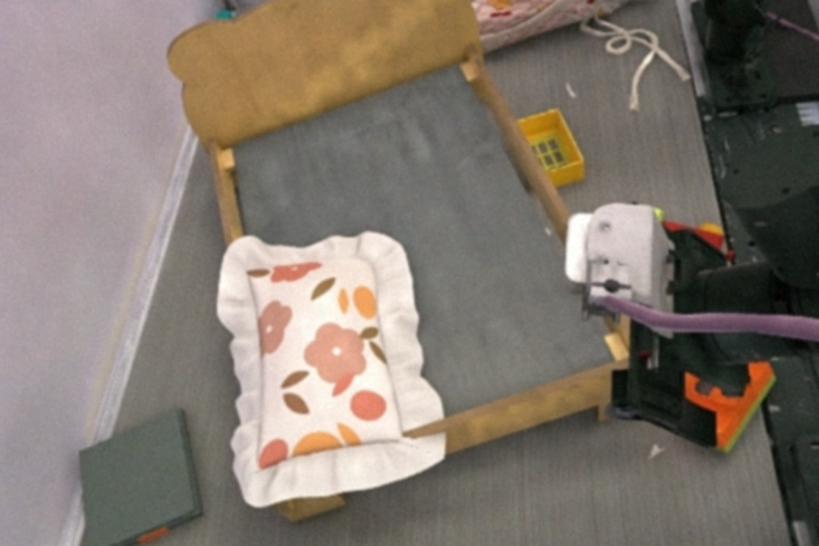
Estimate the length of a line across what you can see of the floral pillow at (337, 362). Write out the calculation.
Physical span: about 19.1 cm
Edges: (235, 373), (421, 354)
Span in pixels = sqrt((421 - 235)^2 + (373 - 354)^2) = 187 px
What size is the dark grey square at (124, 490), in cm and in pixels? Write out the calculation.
Physical span: about 12.9 cm
Edges: (83, 507), (193, 462)
Span in pixels = sqrt((193 - 83)^2 + (507 - 462)^2) = 119 px
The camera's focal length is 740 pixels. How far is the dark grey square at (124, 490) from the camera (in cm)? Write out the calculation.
Distance from the camera = focal length * physical span / span in pixels = 740 * 12.9 / 119 = 80.2 cm
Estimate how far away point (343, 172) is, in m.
0.92
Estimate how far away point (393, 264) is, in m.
0.81
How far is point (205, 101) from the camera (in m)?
0.93
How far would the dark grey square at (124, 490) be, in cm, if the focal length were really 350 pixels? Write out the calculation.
Distance from the camera = focal length * physical span / span in pixels = 350 * 12.9 / 119 = 37.9 cm
